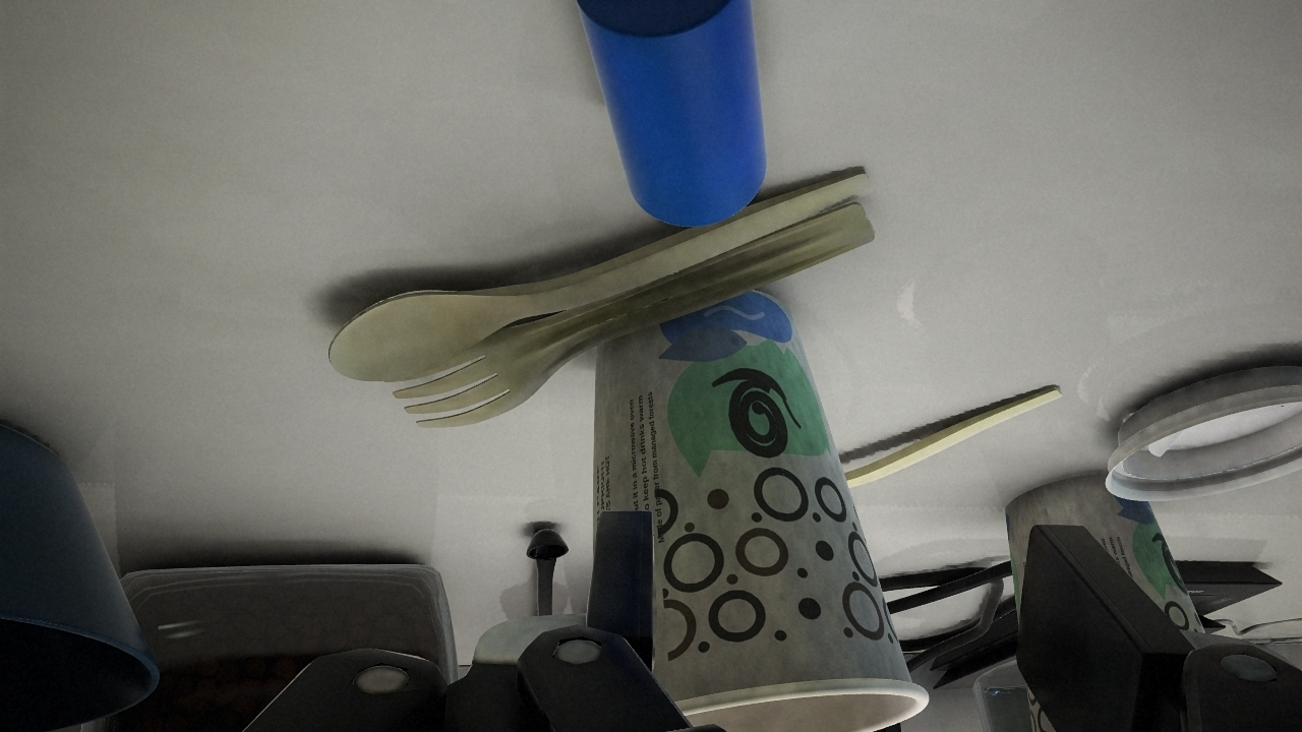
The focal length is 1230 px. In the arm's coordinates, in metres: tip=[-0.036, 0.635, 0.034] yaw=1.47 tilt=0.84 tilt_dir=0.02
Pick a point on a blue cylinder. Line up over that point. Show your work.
Blue cylinder: at (663, 82)
Where the gripper would land: (734, 49)
Error right in the image ~ -0.013 m
Error up in the image ~ -0.002 m
Image right, in the arm's axes = (cos(yaw), sin(yaw)) = (cos(1.47), sin(1.47)) = (0.101, 0.995)
Image up, in the arm's axes = (-sin(yaw), cos(yaw)) = (-0.995, 0.101)
Move = error right * image right + error up * image up = -0.013 * (0.101, 0.995) + (-0.002) * (-0.995, 0.101) = (0.001, -0.013) m
New position = tip + move = (-0.036, 0.635) + (0.001, -0.013) = (-0.035, 0.622) m
Length of the move = sqrt(0.001**2 + (-0.013)**2) = 0.013 m
Lined up already (within 0.02 m)? 0.013 < 0.02, so yes
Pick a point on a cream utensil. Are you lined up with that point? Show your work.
Cream utensil: at (942, 442)
Where the gripper would land: (734, 49)
Error right in the image ~ 0.101 m
Error up in the image ~ -0.243 m
Image right, in the arm's axes = (cos(yaw), sin(yaw)) = (cos(1.47), sin(1.47)) = (0.101, 0.995)
Image up, in the arm's axes = (-sin(yaw), cos(yaw)) = (-0.995, 0.101)
Move = error right * image right + error up * image up = 0.101 * (0.101, 0.995) + (-0.243) * (-0.995, 0.101) = (0.252, 0.076) m
New position = tip + move = (-0.036, 0.635) + (0.252, 0.076) = (0.216, 0.711) m
Length of the move = sqrt(0.252**2 + 0.076**2) = 0.263 m
Lined up (within 0.02 m)? 0.263 >= 0.02, so no
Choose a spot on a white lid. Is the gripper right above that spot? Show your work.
White lid: at (1201, 448)
Where the gripper would land: (734, 49)
Error right in the image ~ 0.221 m
Error up in the image ~ -0.290 m
Image right, in the arm's axes = (cos(yaw), sin(yaw)) = (cos(1.47), sin(1.47)) = (0.101, 0.995)
Image up, in the arm's axes = (-sin(yaw), cos(yaw)) = (-0.995, 0.101)
Move = error right * image right + error up * image up = 0.221 * (0.101, 0.995) + (-0.290) * (-0.995, 0.101) = (0.311, 0.191) m
New position = tip + move = (-0.036, 0.635) + (0.311, 0.191) = (0.275, 0.826) m
Length of the move = sqrt(0.311**2 + 0.191**2) = 0.365 m
Lined up (within 0.02 m)? 0.365 >= 0.02, so no
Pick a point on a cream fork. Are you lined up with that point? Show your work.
Cream fork: at (518, 358)
Where the gripper would land: (734, 49)
Error right in the image ~ -0.046 m
Error up in the image ~ -0.140 m
Image right, in the arm's axes = (cos(yaw), sin(yaw)) = (cos(1.47), sin(1.47)) = (0.101, 0.995)
Image up, in the arm's axes = (-sin(yaw), cos(yaw)) = (-0.995, 0.101)
Move = error right * image right + error up * image up = -0.046 * (0.101, 0.995) + (-0.140) * (-0.995, 0.101) = (0.135, -0.060) m
New position = tip + move = (-0.036, 0.635) + (0.135, -0.060) = (0.099, 0.575) m
Length of the move = sqrt(0.135**2 + (-0.060)**2) = 0.148 m
Lined up (within 0.02 m)? 0.148 >= 0.02, so no
